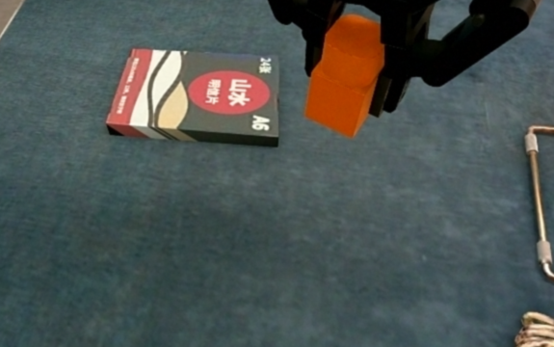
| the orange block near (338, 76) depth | 251 millimeters |
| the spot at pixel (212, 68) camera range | 467 millimeters |
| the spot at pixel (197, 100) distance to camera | 443 millimeters |
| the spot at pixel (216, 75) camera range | 462 millimeters |
